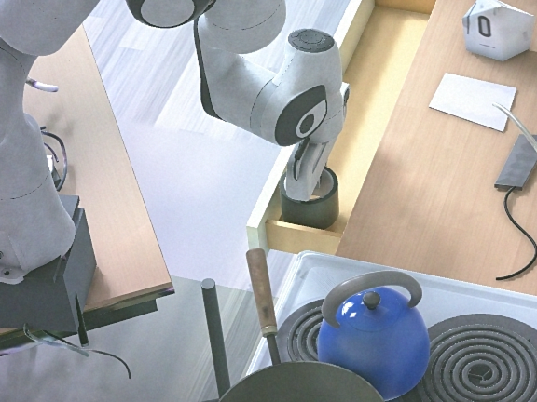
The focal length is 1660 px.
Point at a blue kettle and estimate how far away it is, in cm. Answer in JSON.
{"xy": [409, 345], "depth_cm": 218.3}
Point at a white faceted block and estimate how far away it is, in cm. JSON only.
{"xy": [500, 24], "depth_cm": 269.0}
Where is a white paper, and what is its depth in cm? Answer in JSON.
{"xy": [452, 99], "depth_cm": 269.2}
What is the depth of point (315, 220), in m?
2.60
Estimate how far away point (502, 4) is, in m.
2.69
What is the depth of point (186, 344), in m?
3.52
